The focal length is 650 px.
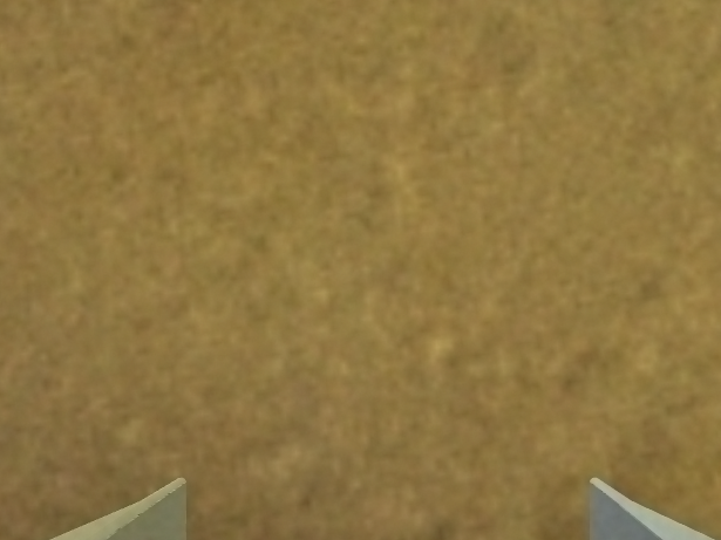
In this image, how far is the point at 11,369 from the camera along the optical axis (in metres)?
0.243

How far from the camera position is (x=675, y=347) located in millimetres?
227

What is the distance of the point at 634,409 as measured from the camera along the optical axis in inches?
8.91

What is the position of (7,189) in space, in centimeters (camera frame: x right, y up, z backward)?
(-12.9, 2.9, -24.9)

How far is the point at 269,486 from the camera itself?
23.3 cm

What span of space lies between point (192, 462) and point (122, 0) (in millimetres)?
174

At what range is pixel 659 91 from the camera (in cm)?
23.7

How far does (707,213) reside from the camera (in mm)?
231

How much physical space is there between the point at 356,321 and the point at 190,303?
0.200 ft

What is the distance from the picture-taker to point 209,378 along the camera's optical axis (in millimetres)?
238

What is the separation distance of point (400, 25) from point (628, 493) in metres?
0.191

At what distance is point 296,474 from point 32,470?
0.094 metres

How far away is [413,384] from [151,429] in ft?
0.313

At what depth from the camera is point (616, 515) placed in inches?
4.32

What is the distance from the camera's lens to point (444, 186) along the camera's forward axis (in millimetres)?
239

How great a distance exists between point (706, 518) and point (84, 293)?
23.8 cm

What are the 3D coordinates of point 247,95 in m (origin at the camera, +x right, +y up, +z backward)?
(-0.041, 0.065, -0.247)

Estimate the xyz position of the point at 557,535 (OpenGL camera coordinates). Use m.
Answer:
(0.070, -0.095, -0.224)
